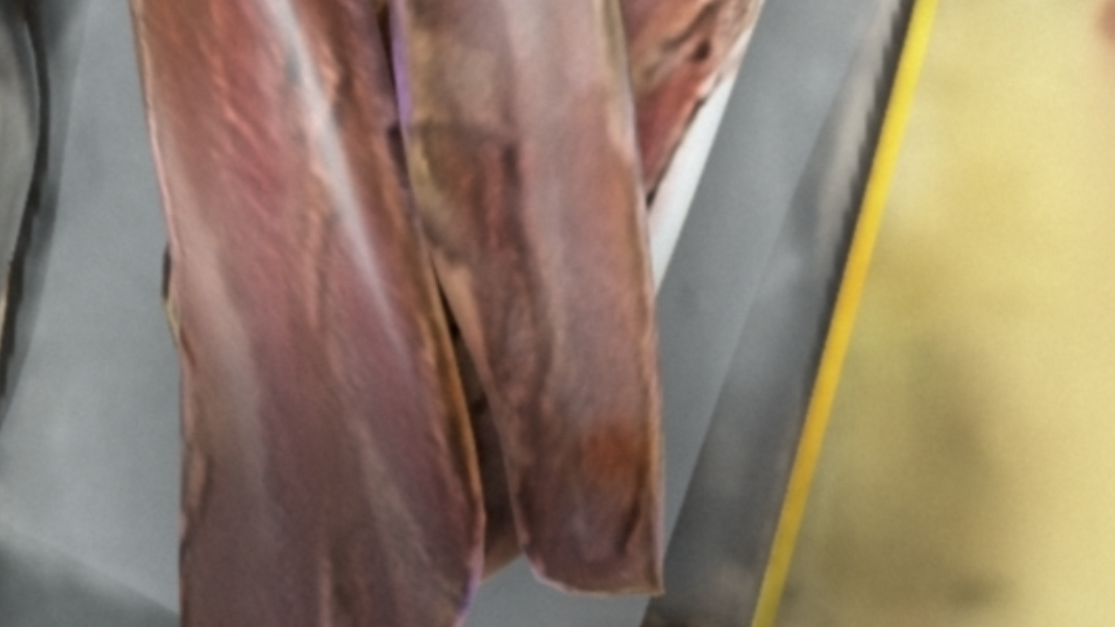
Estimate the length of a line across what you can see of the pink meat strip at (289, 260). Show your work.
True size: about 4.0 cm
Endpoints: (173, 271), (429, 249)
Apparent size = sqrt((429 - 173)^2 + (271 - 249)^2) = 257 px
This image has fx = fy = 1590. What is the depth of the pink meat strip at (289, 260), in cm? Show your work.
Distance = focal length * true size / apparent size = 1590 * 4.0 / 257 = 24.7 cm
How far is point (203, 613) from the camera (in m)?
0.251
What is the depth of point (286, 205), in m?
0.235
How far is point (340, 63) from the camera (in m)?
0.235
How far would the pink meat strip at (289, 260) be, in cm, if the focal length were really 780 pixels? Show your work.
Distance = focal length * true size / apparent size = 780 * 4.0 / 257 = 12.1 cm
